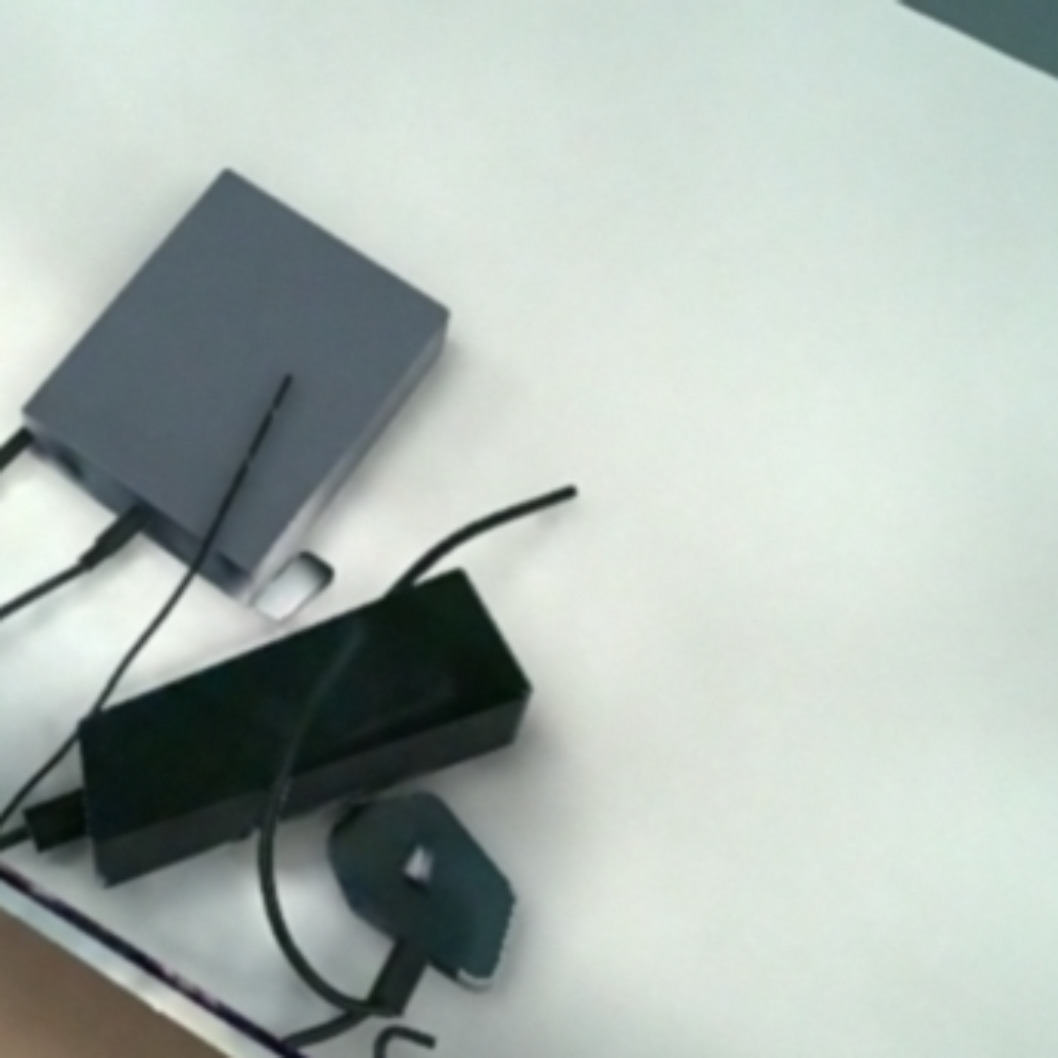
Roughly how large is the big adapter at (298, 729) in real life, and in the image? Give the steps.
Actual size: about 23.2 cm
Endpoints: (30, 837), (508, 646)
Size in the image = sqrt((508 - 30)^2 + (837 - 646)^2) = 515 px
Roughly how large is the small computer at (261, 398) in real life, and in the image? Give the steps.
Actual size: about 15.2 cm
Endpoints: (120, 292), (355, 468)
Size in the image = sqrt((355 - 120)^2 + (468 - 292)^2) = 294 px
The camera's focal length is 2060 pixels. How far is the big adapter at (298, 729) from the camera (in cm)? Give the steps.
Depth = focal length * actual size / size in the image = 2060 * 23.2 / 515 = 92.8 cm
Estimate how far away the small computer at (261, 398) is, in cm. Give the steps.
Depth = focal length * actual size / size in the image = 2060 * 15.2 / 294 = 106.5 cm
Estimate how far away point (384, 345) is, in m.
1.044
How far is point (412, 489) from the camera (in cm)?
104.6
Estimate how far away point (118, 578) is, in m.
1.009
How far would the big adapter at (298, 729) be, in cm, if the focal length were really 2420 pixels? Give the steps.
Depth = focal length * actual size / size in the image = 2420 * 23.2 / 515 = 109.0 cm
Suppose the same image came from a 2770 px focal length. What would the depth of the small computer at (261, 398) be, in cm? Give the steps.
Depth = focal length * actual size / size in the image = 2770 * 15.2 / 294 = 143.2 cm
